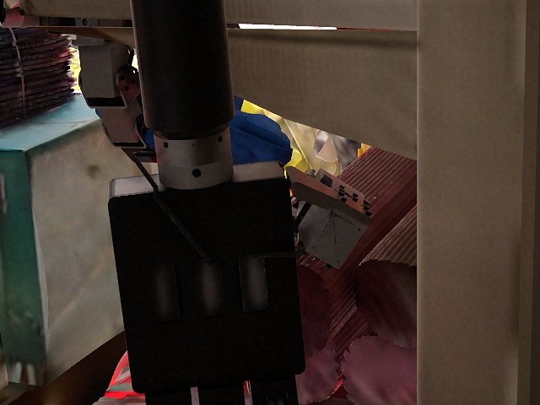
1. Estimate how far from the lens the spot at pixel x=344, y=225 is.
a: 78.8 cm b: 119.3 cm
a
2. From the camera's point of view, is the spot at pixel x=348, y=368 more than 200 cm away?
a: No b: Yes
a
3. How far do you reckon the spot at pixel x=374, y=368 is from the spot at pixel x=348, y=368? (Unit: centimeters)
1.9 cm
